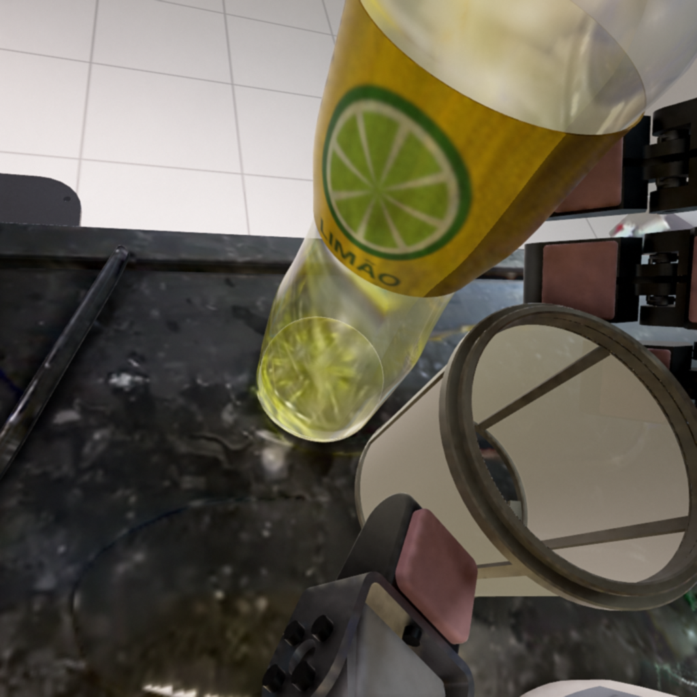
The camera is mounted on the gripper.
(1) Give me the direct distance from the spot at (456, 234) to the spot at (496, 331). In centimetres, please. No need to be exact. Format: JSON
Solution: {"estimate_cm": 4}
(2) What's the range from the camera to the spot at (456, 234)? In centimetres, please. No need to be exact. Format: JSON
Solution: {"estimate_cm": 10}
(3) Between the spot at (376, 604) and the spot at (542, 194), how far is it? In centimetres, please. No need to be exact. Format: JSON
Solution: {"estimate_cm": 9}
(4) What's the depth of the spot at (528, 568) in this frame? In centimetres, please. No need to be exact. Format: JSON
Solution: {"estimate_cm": 10}
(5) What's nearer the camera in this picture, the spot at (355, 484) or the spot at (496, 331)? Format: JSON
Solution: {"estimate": "spot at (496, 331)"}
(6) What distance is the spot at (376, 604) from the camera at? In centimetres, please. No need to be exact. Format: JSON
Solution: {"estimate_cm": 10}
